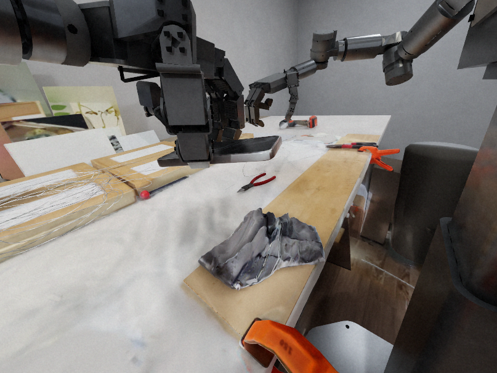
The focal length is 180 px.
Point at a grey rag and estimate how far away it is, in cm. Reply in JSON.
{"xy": [253, 242], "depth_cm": 27.3}
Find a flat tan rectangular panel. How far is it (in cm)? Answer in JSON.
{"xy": [105, 163], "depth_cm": 72.4}
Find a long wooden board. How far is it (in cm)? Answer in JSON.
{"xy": [342, 170], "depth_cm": 56.2}
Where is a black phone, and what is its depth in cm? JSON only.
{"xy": [233, 155], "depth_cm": 20.7}
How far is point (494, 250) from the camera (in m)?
0.15
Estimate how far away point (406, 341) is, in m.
0.29
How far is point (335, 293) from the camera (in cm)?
117.9
